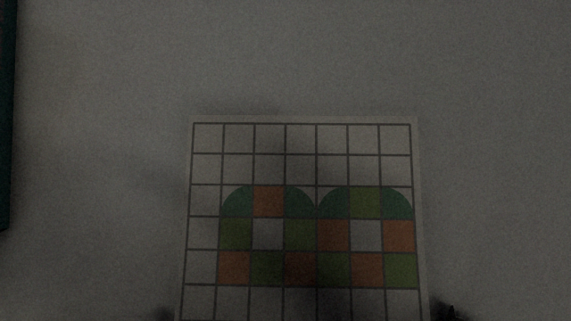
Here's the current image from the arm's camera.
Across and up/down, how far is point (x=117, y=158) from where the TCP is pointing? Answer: Left by 7.0 cm, up by 4.2 cm
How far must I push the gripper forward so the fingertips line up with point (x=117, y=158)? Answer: 4.1 cm
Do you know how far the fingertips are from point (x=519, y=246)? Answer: 8.5 cm
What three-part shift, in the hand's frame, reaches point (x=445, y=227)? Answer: Right by 5.4 cm, up by 2.2 cm, forward by 2.6 cm
